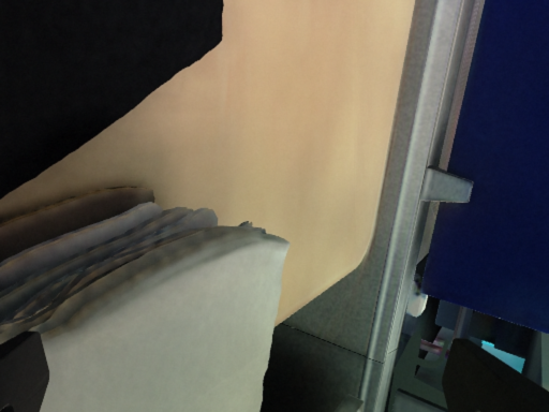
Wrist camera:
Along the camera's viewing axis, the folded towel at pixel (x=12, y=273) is twenty-one centimetres out.
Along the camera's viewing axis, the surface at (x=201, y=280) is twenty-two centimetres out.
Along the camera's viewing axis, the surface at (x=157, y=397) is twenty-one centimetres out.
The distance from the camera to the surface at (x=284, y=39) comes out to forty centimetres.
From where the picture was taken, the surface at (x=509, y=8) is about sixty-six centimetres away.
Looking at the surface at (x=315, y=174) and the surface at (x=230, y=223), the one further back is the surface at (x=315, y=174).
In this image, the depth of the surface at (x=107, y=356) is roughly eighteen centimetres.
